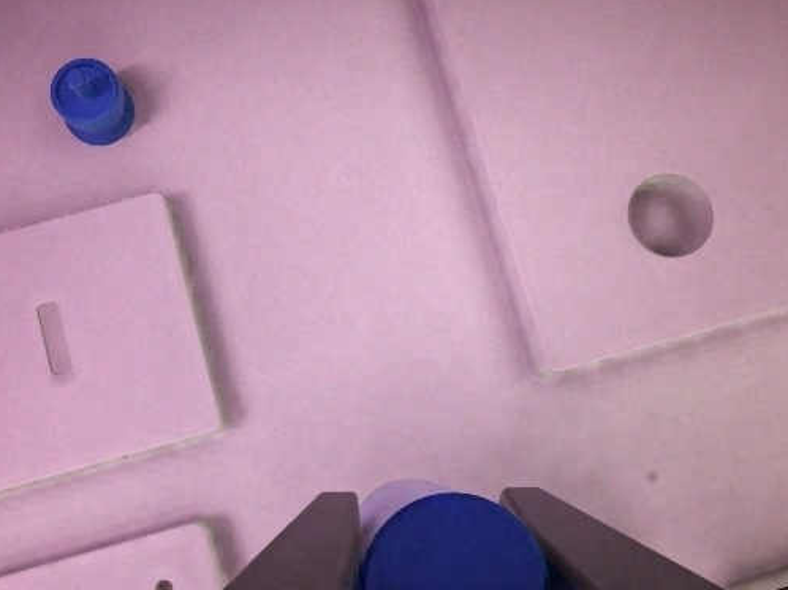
At what distance from the camera does the blue short cylinder at (105, 124) appear? Give it in m. Leave out the unit. -> 0.201
How wide do my fingers need to spread to hold the blue short cylinder at (105, 124)? Give it in m. Leave out the unit. -> 0.013
From the image, estimate how long the blue short cylinder at (105, 124) really is. Give it in m. Leave out the unit. -> 0.019
